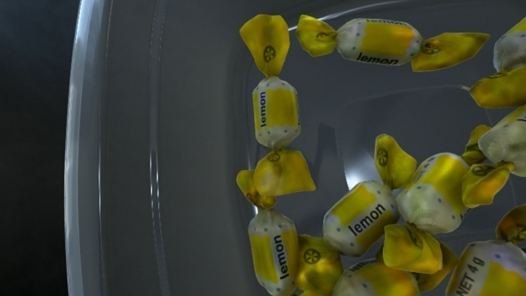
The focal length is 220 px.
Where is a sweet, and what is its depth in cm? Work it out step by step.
Position in the image: (288, 164)
Endpoints: (255, 16), (286, 194)
Apparent size = sqrt((286 - 255)**2 + (194 - 16)**2) = 181 px
Real size ~ 5.8 cm
Depth = focal length * real size / apparent size = 220 * 5.8 / 181 = 7.0 cm
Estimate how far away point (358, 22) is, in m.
0.074
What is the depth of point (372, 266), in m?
0.066
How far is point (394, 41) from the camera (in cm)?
7.1
